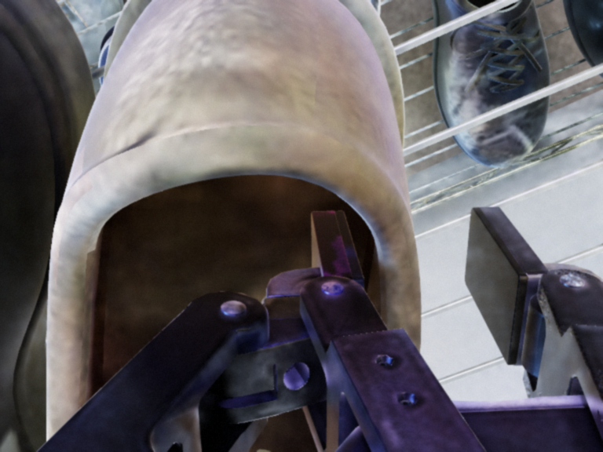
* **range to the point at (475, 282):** 16.8 centimeters
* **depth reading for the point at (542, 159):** 68.1 centimeters
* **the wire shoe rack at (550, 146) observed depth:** 69.6 centimeters
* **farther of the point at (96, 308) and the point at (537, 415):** the point at (96, 308)
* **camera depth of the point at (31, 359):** 22.1 centimeters
